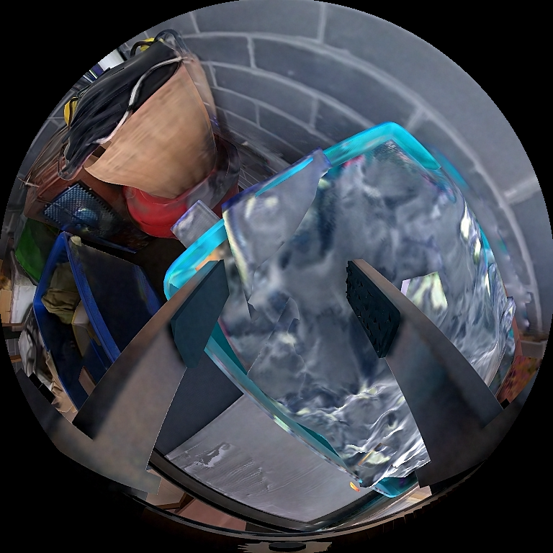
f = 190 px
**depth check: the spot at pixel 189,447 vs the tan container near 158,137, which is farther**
tan container near 158,137

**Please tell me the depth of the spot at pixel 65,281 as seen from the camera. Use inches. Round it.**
16

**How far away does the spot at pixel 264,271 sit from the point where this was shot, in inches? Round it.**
4

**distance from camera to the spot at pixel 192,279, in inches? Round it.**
3

